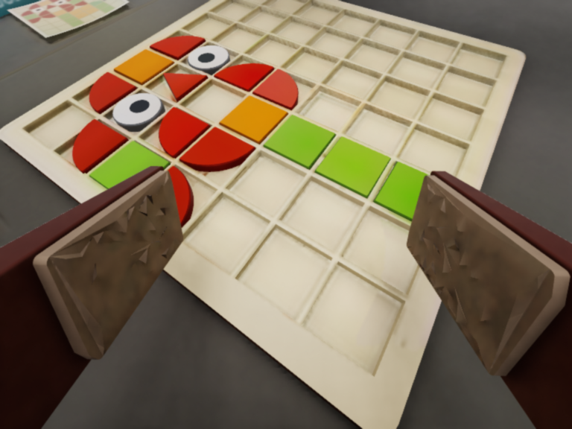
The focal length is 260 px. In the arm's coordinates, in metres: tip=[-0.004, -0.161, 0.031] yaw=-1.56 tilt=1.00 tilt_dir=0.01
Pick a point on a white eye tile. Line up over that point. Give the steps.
White eye tile: pixel (217, 60)
Going straight down, the gripper lands at: (293, 252)
Offset right in the image ~ -0.049 m
Offset up in the image ~ 0.123 m
Image right, in the arm's axes = (cos(yaw), sin(yaw)) = (cos(-1.56), sin(-1.56)) = (0.011, -1.000)
Image up, in the arm's axes = (-sin(yaw), cos(yaw)) = (1.000, 0.011)
Move = offset right * image right + offset up * image up = -0.049 * (0.011, -1.000) + 0.123 * (1.000, 0.011) = (0.122, 0.050) m
Target = tip + move = (-0.004, -0.161) + (0.122, 0.050) = (0.118, -0.111) m
Distance to move = sqrt(0.122**2 + 0.050**2) = 0.132 m
Lined up before the move (within 0.02 m)? 0.132 >= 0.02, so no
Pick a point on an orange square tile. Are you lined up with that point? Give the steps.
Orange square tile: pixel (154, 62)
Going straight down, the gripper lands at: (293, 252)
Offset right in the image ~ -0.088 m
Offset up in the image ~ 0.120 m
Image right, in the arm's axes = (cos(yaw), sin(yaw)) = (cos(-1.56), sin(-1.56)) = (0.011, -1.000)
Image up, in the arm's axes = (-sin(yaw), cos(yaw)) = (1.000, 0.011)
Move = offset right * image right + offset up * image up = -0.088 * (0.011, -1.000) + 0.120 * (1.000, 0.011) = (0.119, 0.089) m
Target = tip + move = (-0.004, -0.161) + (0.119, 0.089) = (0.115, -0.072) m
Distance to move = sqrt(0.119**2 + 0.089**2) = 0.149 m
Lined up (within 0.02 m)? 0.149 >= 0.02, so no
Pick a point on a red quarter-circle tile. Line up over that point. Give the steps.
Red quarter-circle tile: pixel (223, 144)
Going straight down, the gripper lands at: (293, 252)
Offset right in the image ~ -0.034 m
Offset up in the image ~ 0.053 m
Image right, in the arm's axes = (cos(yaw), sin(yaw)) = (cos(-1.56), sin(-1.56)) = (0.011, -1.000)
Image up, in the arm's axes = (-sin(yaw), cos(yaw)) = (1.000, 0.011)
Move = offset right * image right + offset up * image up = -0.034 * (0.011, -1.000) + 0.053 * (1.000, 0.011) = (0.053, 0.035) m
Target = tip + move = (-0.004, -0.161) + (0.053, 0.035) = (0.049, -0.126) m
Distance to move = sqrt(0.053**2 + 0.035**2) = 0.064 m
Lined up before the move (within 0.02 m)? 0.064 >= 0.02, so no
